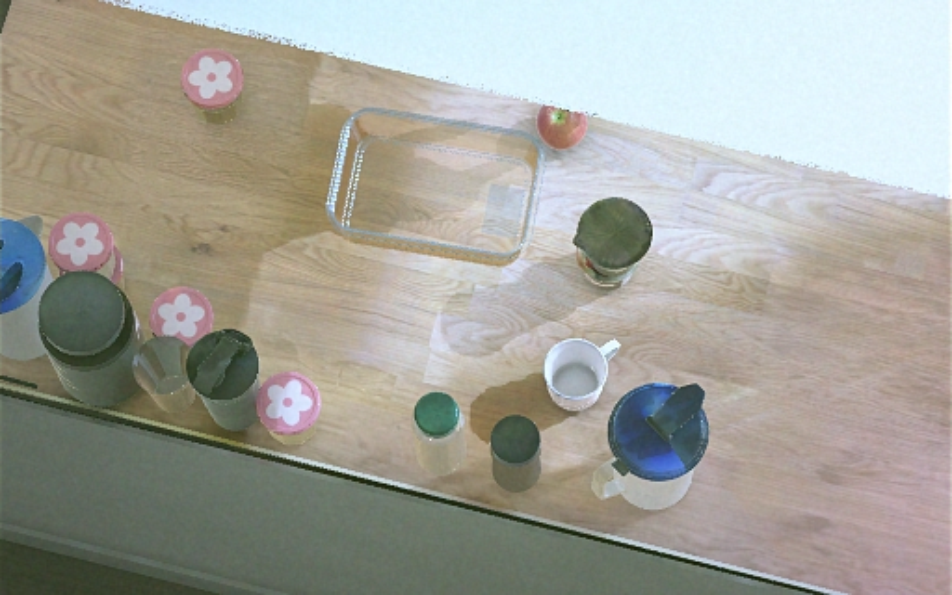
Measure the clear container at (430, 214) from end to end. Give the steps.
Actual size ≈ 28.2 cm
Edges: (333, 169), (538, 203)
Size in the image = √((538 − 333)² + (203 − 169)²) = 208 px
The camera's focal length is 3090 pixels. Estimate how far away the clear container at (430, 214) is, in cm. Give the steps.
Distance = focal length × actual size ÷ size in the image = 3090 × 28.2 ÷ 208 = 418.9 cm
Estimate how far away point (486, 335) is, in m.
4.17
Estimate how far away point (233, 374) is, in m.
3.94
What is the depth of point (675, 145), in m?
4.25
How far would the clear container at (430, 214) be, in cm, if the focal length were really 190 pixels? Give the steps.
Distance = focal length × actual size ÷ size in the image = 190 × 28.2 ÷ 208 = 25.8 cm
